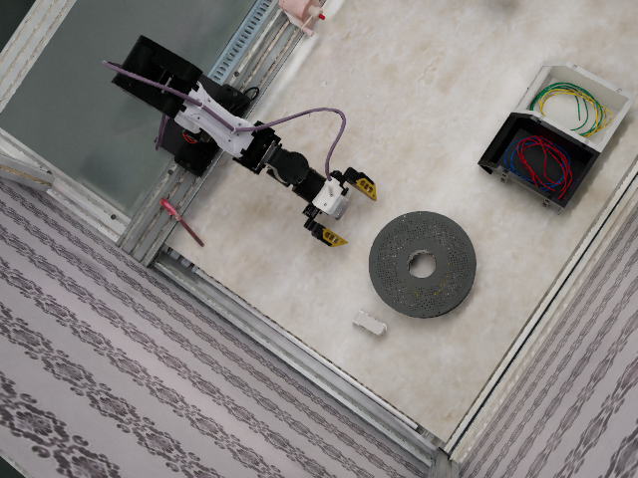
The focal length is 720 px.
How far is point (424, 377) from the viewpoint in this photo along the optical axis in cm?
138.2

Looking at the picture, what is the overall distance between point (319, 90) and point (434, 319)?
526 millimetres

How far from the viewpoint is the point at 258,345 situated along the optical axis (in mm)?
1500

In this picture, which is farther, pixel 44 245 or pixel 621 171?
pixel 621 171

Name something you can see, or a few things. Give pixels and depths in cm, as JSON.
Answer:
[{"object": "green cable", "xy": [538, 96], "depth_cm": 139.0}, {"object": "black box", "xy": [579, 153], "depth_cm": 134.0}, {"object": "small light grey block", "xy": [367, 323], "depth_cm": 138.3}, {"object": "dark grey spool", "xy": [428, 310], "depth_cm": 139.5}]

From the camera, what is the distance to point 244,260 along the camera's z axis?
1.482 metres

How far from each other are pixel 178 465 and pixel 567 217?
0.955m

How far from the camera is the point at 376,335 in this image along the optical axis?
1.410 metres

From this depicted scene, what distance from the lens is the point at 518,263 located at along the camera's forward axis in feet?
4.518

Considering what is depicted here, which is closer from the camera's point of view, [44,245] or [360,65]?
[44,245]

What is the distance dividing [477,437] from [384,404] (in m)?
0.184

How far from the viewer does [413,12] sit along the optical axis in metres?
1.484

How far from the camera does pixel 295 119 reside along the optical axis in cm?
150.1

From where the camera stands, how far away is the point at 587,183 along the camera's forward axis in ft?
4.503

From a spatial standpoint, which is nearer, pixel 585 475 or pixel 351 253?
pixel 585 475

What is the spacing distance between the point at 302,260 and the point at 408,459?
434 millimetres

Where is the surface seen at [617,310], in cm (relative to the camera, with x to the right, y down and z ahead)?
(37.0, 8.8, 89.3)

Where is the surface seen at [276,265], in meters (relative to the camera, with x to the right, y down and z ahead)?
(-0.086, 0.054, 1.467)
